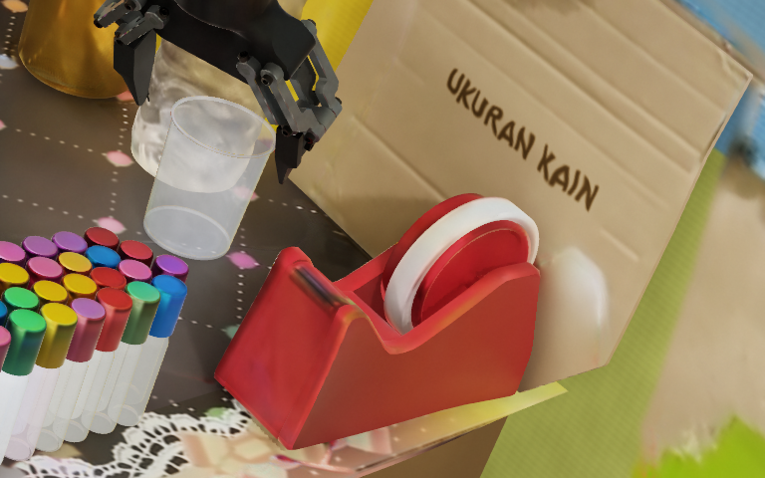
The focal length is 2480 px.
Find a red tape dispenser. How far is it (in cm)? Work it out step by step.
Location: (402, 350)
Edges: (219, 362), (539, 281)
Size in pixels = √((539 - 219)² + (362 - 281)²) = 330 px
True size ≈ 16.6 cm
Depth = focal length × true size / size in pixels = 2480 × 16.6 / 330 = 124.8 cm
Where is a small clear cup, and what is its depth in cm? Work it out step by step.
Location: (219, 171)
Edges: (190, 258), (230, 101)
Size in pixels = √((230 - 190)² + (258 - 101)²) = 162 px
True size ≈ 8.6 cm
Depth = focal length × true size / size in pixels = 2480 × 8.6 / 162 = 131.7 cm
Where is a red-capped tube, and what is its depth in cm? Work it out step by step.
Location: (108, 275)
Edges: (91, 278), (125, 278)
Size in pixels = 125 - 91 = 34 px
True size ≈ 1.6 cm
Depth = focal length × true size / size in pixels = 2480 × 1.6 / 34 = 116.7 cm
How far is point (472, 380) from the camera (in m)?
1.244
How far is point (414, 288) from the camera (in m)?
1.195
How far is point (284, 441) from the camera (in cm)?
116.5
